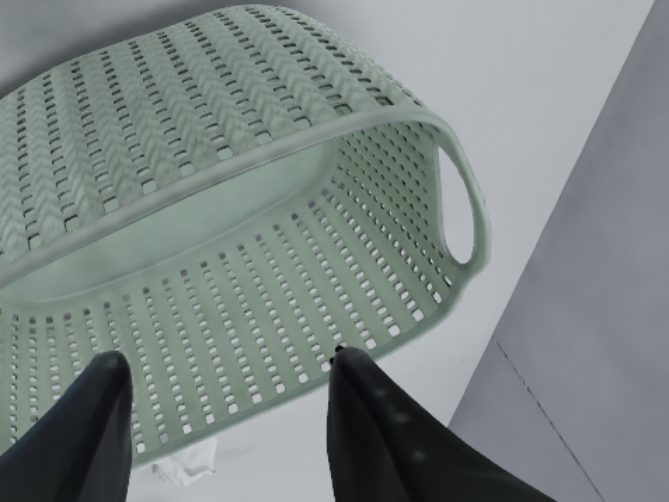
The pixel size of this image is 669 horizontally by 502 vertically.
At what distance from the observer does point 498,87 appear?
0.34 metres

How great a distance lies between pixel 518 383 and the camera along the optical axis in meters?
0.59

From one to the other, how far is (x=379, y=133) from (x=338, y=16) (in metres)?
0.05

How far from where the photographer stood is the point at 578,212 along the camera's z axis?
1.480 feet

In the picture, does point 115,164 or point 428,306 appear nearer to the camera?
point 115,164

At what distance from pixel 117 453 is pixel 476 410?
612mm

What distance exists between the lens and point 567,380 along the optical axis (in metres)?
0.52

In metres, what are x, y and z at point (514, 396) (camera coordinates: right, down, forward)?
(0.144, 0.119, 0.603)

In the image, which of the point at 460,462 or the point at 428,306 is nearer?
the point at 460,462

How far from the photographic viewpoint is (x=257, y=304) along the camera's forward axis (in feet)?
1.04

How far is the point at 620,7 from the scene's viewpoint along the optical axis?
33.6 cm

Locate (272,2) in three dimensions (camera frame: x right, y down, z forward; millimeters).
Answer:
(-24, -96, 245)

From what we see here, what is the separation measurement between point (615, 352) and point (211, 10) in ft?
1.15

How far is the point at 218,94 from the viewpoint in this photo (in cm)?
18.4

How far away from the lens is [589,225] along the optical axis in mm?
446

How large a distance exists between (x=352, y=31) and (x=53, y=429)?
22.5cm

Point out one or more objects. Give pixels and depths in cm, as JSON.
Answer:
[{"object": "green basket", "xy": [164, 143], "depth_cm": 17.5}]
